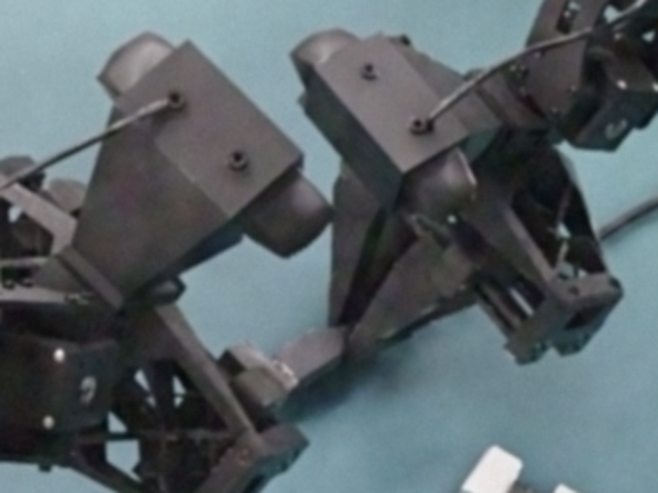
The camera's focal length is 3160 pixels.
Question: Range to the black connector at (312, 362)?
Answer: I'd estimate 51.7 in.

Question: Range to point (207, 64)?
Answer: I'd estimate 41.0 in.

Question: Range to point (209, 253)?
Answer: I'd estimate 41.2 in.

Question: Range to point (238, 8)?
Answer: I'd estimate 56.4 in.

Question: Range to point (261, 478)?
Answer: I'd estimate 43.2 in.

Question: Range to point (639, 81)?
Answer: I'd estimate 48.5 in.

